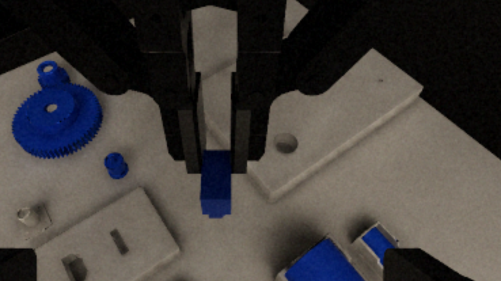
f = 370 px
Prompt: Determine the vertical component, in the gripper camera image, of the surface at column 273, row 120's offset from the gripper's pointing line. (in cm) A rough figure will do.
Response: up by 4 centimeters

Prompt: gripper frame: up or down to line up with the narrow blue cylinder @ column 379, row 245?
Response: down

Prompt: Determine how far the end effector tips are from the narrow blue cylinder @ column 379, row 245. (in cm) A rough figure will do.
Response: 15 centimeters

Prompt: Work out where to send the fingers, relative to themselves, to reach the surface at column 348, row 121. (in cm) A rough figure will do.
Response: right by 9 centimeters, up by 4 centimeters, forward by 17 centimeters

